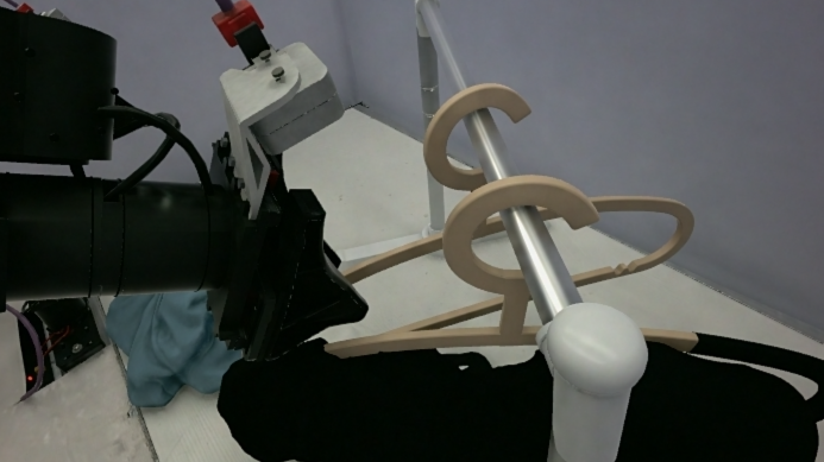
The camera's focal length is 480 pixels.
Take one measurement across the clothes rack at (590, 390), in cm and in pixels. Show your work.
Actual span ~ 11.0 cm
Opposite edges: (528, 205), (615, 458)
Span in the image = sqrt((615 - 528)**2 + (458 - 205)**2) = 268 px
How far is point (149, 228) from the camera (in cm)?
22.0
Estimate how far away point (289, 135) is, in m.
0.211
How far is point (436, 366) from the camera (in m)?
0.319
